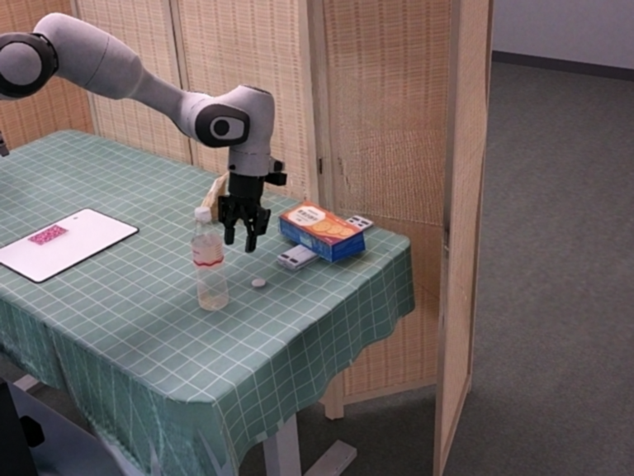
**Question:** I'd like to know which is nearer the camera: the surface at [153, 305] or the surface at [371, 373].
**Answer:** The surface at [153, 305]

**Question:** Which is nearest the camera out of the surface at [295, 140] and the clear plastic bottle near [204, 243]?
**Answer:** The clear plastic bottle near [204, 243]

**Question:** How far does the surface at [215, 311] lie from the point of view of this shot? Round it.
**Answer:** Around 1.5 meters

**Question:** Range to the surface at [147, 135]? Round it.
**Answer:** Around 2.3 meters

**Question:** Okay, the surface at [243, 234] versus the surface at [152, 136]: which one's closer to the camera?
**Answer:** The surface at [243, 234]

